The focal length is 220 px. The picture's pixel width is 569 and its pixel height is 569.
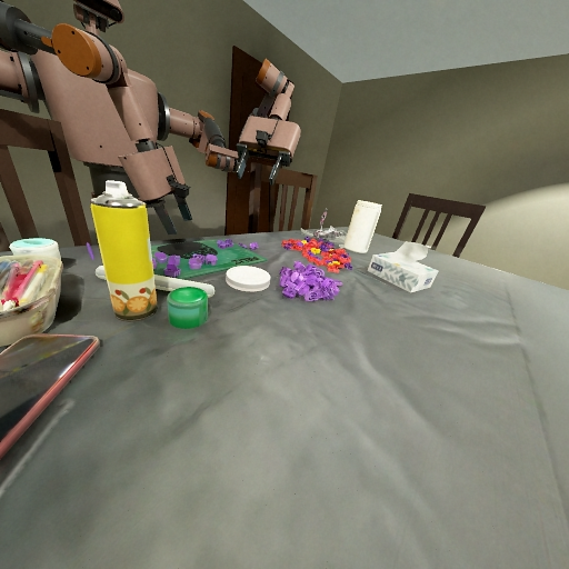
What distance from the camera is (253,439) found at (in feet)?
0.699

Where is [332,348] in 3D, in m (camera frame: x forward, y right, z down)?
(0.350, 0.077, 0.102)

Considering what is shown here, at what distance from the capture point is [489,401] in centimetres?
30.5

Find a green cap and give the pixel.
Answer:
(183, 315)

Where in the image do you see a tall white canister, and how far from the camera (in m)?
[358, 241], 0.874 m

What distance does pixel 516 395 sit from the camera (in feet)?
1.065

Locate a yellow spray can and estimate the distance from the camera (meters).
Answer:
(117,218), 0.263 meters

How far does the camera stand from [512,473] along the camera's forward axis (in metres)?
0.224

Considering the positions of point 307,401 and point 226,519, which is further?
point 307,401

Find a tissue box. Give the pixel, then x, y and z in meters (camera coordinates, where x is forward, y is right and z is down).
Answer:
(418, 277), at (0.588, 0.359, -0.019)

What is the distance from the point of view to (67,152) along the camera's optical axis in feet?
1.955

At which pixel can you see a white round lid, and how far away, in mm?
[257, 277], 496 mm

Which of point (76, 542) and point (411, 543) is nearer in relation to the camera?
point (76, 542)

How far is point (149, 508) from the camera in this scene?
6.33 inches

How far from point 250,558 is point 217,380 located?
147 mm

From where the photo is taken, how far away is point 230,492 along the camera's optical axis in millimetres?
176

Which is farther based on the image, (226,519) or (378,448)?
(378,448)

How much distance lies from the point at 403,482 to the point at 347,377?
0.383 ft

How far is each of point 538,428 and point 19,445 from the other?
21.76 inches

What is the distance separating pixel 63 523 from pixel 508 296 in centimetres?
106.4

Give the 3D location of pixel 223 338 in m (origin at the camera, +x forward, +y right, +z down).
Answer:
(0.330, -0.091, 0.081)

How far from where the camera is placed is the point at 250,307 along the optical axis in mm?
416
